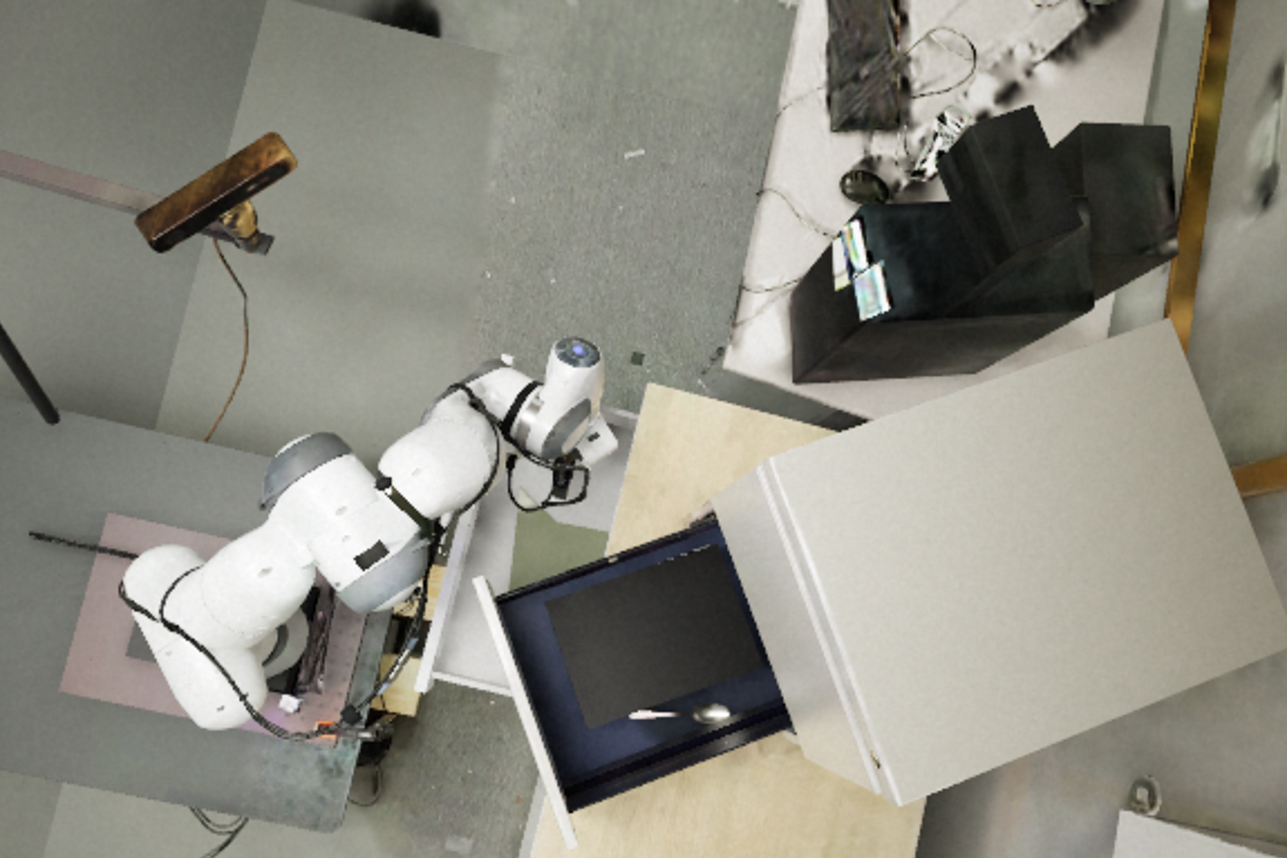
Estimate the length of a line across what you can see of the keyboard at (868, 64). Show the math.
Real size ≈ 14.2 cm
Opposite edges: (830, 66), (899, 64)
Apparent size = sqrt((899 - 830)^2 + (66 - 64)^2) = 69 px
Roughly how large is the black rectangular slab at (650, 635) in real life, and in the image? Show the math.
Real size ≈ 28.9 cm
Opposite edges: (566, 665), (740, 605)
Apparent size = sqrt((740 - 566)^2 + (665 - 605)^2) = 184 px
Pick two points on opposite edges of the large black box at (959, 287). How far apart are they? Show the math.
Real size ≈ 52.2 cm
Opposite edges: (790, 297), (1094, 280)
Apparent size = sqrt((1094 - 790)^2 + (297 - 280)^2) = 304 px
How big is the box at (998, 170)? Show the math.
Real size ≈ 21.9 cm
Opposite edges: (979, 123), (1035, 257)
Apparent size = sqrt((1035 - 979)^2 + (257 - 123)^2) = 145 px
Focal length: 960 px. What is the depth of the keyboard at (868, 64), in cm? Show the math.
Distance = focal length * real size / apparent size = 960 * 14.2 / 69 = 197.6 cm
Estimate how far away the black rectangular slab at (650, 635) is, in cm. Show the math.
Distance = focal length * real size / apparent size = 960 * 28.9 / 184 = 150.8 cm
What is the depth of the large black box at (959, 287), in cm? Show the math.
Distance = focal length * real size / apparent size = 960 * 52.2 / 304 = 164.8 cm
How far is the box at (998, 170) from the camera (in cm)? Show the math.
Distance = focal length * real size / apparent size = 960 * 21.9 / 145 = 145.0 cm
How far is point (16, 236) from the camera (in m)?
2.455
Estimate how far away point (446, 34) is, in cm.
261.5
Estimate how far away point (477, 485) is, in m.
1.144
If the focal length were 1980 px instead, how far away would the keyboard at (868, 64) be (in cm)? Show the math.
Distance = focal length * real size / apparent size = 1980 * 14.2 / 69 = 407.5 cm
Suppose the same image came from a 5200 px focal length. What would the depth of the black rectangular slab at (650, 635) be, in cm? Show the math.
Distance = focal length * real size / apparent size = 5200 * 28.9 / 184 = 816.7 cm
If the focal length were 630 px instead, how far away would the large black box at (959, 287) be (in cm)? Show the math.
Distance = focal length * real size / apparent size = 630 * 52.2 / 304 = 108.2 cm
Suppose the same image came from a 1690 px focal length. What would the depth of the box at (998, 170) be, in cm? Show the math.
Distance = focal length * real size / apparent size = 1690 * 21.9 / 145 = 255.2 cm
